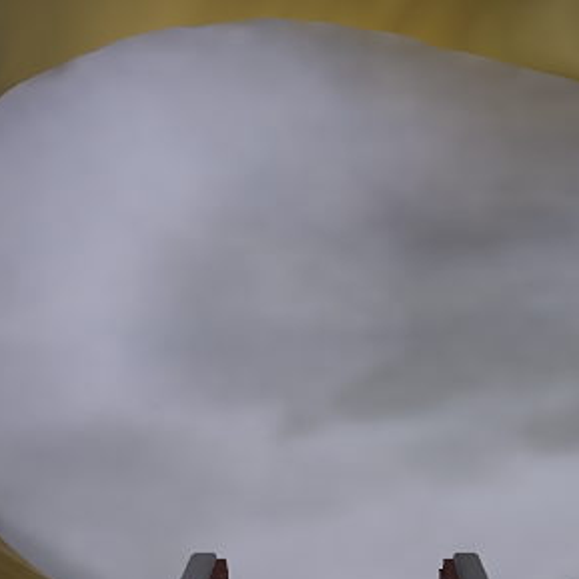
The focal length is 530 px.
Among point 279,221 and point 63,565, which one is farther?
point 63,565

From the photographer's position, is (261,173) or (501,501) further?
(501,501)

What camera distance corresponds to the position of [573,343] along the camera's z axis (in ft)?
0.339

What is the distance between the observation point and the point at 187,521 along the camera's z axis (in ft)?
0.627

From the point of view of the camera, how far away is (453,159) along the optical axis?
0.113m

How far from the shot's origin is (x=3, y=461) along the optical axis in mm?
183

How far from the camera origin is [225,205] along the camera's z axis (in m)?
0.125

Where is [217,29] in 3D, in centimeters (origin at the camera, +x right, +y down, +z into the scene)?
(-1.5, -5.6, 12.7)

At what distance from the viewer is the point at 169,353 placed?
0.473 feet

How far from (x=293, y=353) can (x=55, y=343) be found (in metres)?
0.068

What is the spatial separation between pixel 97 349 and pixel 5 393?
0.145 ft

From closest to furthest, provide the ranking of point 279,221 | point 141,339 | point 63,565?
point 279,221, point 141,339, point 63,565

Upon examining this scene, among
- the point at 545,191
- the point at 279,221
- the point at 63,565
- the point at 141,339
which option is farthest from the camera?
the point at 63,565

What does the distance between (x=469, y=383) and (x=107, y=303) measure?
93mm

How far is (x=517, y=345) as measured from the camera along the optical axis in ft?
0.354

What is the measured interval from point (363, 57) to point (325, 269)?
5.1cm

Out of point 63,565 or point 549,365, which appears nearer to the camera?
point 549,365

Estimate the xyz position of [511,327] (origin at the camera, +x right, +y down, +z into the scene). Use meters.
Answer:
(0.046, 0.008, 0.106)

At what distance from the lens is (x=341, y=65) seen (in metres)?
0.127

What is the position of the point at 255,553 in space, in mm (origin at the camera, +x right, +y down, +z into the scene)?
(-13, 103, 199)

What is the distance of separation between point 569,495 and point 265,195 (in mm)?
126

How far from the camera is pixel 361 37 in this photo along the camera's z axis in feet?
0.446

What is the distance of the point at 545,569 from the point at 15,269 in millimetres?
206
